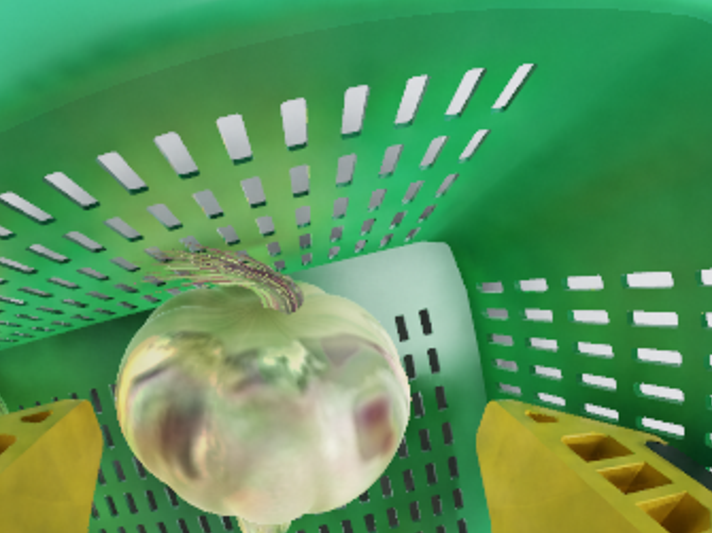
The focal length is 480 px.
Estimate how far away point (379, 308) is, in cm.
13.7
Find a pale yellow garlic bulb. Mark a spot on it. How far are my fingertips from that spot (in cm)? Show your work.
Where the fingertips would meet: at (288, 425), depth ≈ 9.8 cm
Pale yellow garlic bulb: at (294, 368), depth ≈ 8.2 cm
Ahead = object depth - fingertip depth = 8.2 - 9.8 = -1.6 cm
Right of the fingertips ≈ 0.2 cm
Down from the fingertips ≈ -1.4 cm
Distance = √(ahead² + right² + down²) = √((-1.6)² + 0.2² + (-1.4)²) = 2.1 cm
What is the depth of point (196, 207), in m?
0.070
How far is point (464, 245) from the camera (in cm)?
13.0
